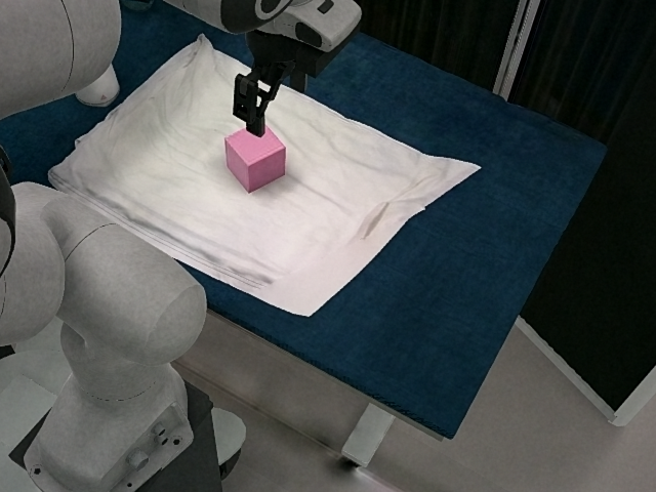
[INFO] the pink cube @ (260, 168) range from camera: 1.30 m.
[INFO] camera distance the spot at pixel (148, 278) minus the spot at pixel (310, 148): -0.61 m.
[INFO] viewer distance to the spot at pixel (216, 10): 0.76 m.
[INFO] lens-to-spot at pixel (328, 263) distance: 1.27 m.
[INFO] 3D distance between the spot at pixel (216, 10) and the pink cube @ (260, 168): 0.56 m.
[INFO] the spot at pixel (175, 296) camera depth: 0.79 m.
